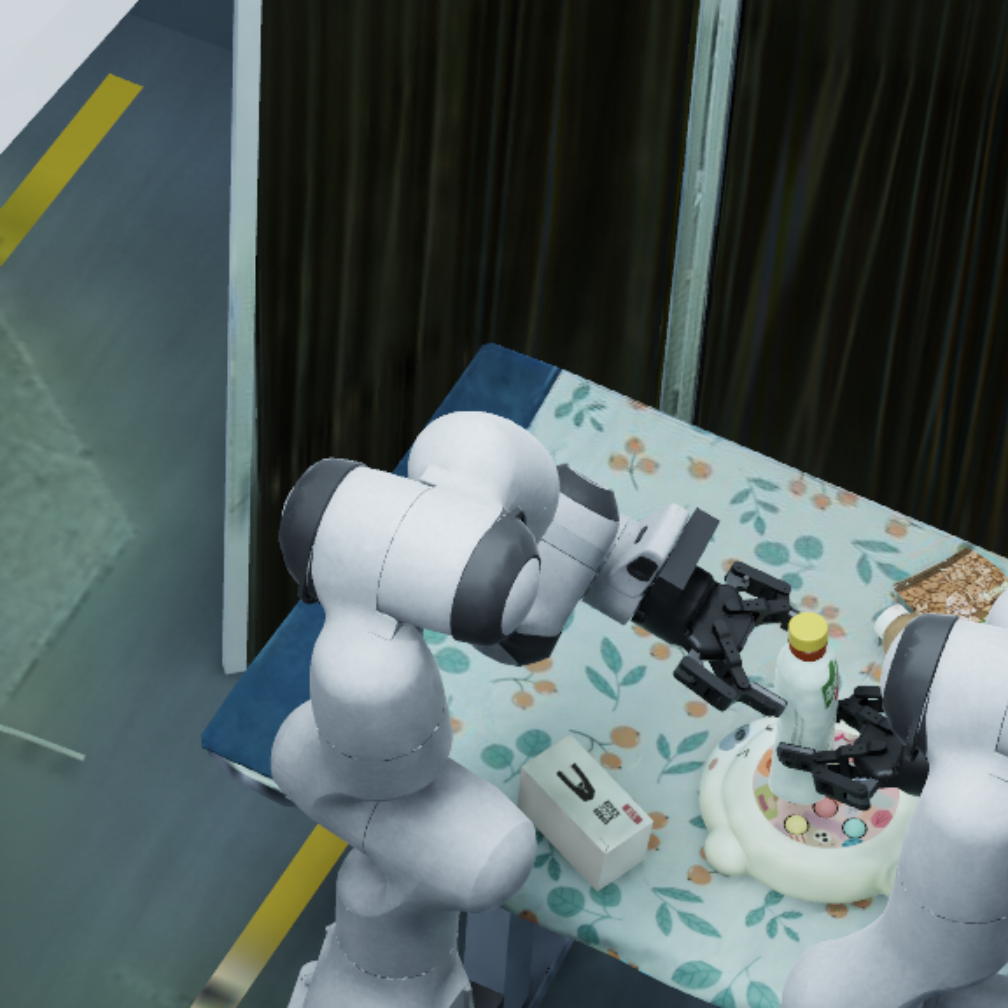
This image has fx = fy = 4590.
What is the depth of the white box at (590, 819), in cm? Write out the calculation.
Real size ≈ 13.9 cm
Edge pixels: (533, 759), (634, 866)
Apparent size = √((634 - 533)² + (866 - 759)²) = 147 px
Distance = focal length · real size / apparent size = 4590 · 13.9 / 147 = 434.0 cm
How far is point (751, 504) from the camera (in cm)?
465.6
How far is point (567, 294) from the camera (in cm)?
503.6
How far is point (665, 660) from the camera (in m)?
4.53
